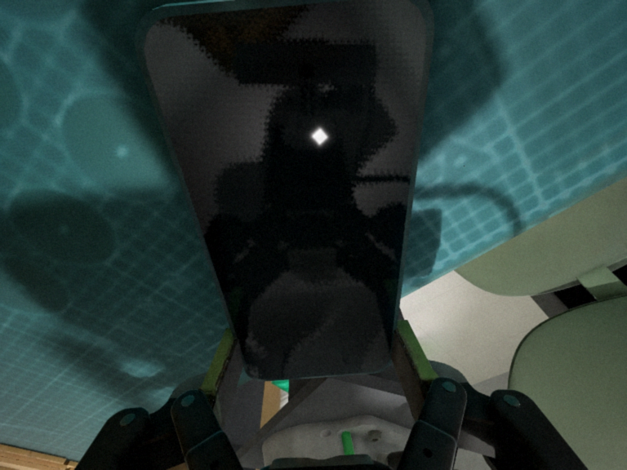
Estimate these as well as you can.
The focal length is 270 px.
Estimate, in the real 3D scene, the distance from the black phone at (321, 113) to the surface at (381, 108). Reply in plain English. The Euclidean distance from the black phone at (321, 113) to the surface at (381, 108) measures 18 millimeters.
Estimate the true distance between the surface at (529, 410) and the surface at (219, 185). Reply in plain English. Straight-line distance, the surface at (529, 410) to the surface at (219, 185): 127 millimeters.
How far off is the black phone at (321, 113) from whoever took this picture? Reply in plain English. The camera is separated from the black phone at (321, 113) by 83 millimeters.
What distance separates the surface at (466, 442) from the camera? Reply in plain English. Looking through the camera, the surface at (466, 442) is about 97 millimeters away.
